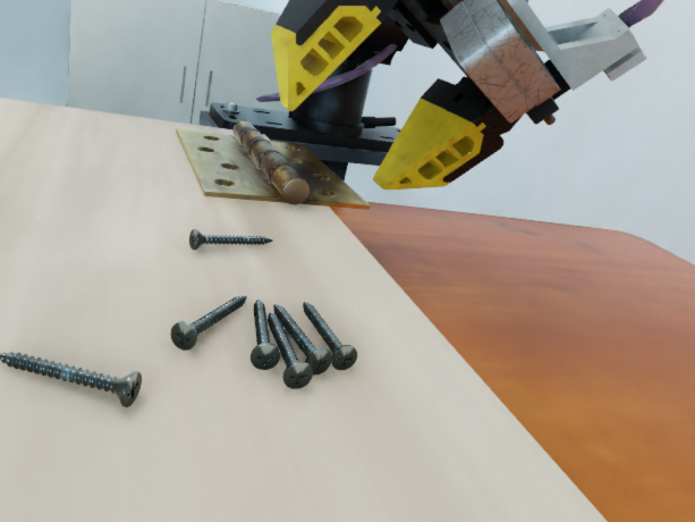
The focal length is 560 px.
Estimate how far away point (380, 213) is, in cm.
37.3
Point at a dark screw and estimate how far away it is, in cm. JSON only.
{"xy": [127, 387], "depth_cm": 10.6}
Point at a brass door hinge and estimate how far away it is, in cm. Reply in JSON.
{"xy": [234, 163], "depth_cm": 27.2}
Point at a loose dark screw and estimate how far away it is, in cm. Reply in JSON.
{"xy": [198, 237], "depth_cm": 17.7}
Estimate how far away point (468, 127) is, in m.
0.292
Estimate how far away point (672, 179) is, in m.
1.046
